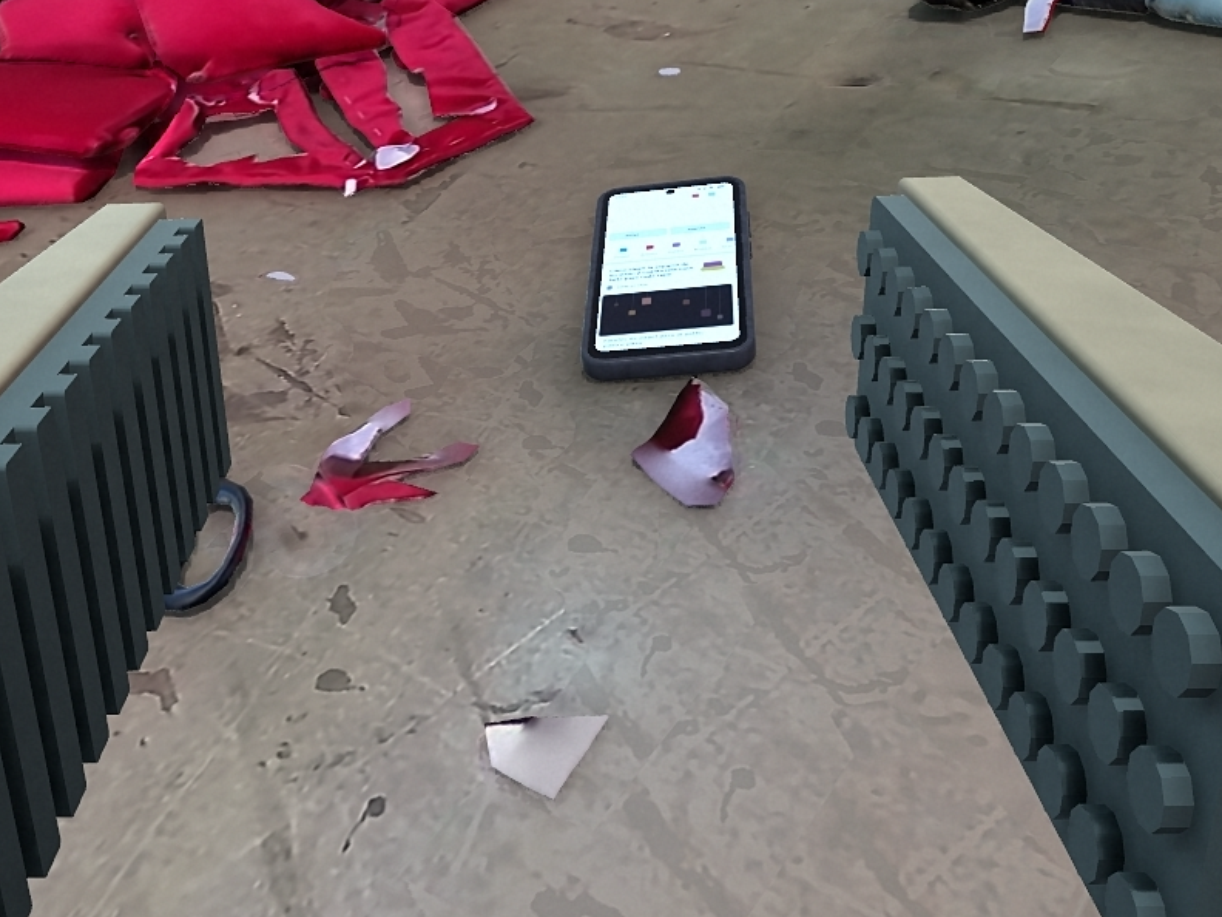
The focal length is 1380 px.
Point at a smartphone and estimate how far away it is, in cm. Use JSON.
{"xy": [667, 266], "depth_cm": 69.9}
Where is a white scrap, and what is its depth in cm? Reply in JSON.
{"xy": [560, 747], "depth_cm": 47.9}
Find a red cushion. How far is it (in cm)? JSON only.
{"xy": [76, 5], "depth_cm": 106.2}
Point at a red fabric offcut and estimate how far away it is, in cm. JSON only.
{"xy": [482, 91], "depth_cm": 93.5}
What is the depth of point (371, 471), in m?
0.62
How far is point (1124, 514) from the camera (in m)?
0.06
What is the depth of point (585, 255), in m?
0.75
